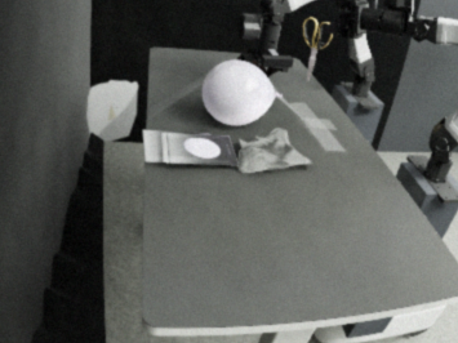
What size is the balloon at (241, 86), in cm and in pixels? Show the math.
Actual span ≈ 16.7 cm
Edge pixels: (212, 116), (259, 69)
Span in pixels = √((259 - 212)² + (116 - 69)²) = 66 px
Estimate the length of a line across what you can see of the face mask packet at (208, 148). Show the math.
Actual span ≈ 15.0 cm
Edge pixels: (167, 147), (233, 150)
Span in pixels = √((233 - 167)² + (150 - 147)²) = 66 px
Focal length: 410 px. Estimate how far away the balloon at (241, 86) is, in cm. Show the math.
Distance from the camera = focal length × actual span / span in pixels = 410 × 16.7 / 66 = 103.7 cm
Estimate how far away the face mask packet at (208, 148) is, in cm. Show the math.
Distance from the camera = focal length × actual span / span in pixels = 410 × 15.0 / 66 = 93.2 cm
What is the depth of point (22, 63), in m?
1.002
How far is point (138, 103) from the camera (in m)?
2.397
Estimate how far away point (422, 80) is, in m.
2.462
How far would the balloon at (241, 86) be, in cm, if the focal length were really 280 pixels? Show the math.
Distance from the camera = focal length × actual span / span in pixels = 280 × 16.7 / 66 = 70.8 cm
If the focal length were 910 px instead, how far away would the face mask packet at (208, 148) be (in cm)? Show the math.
Distance from the camera = focal length × actual span / span in pixels = 910 × 15.0 / 66 = 206.8 cm
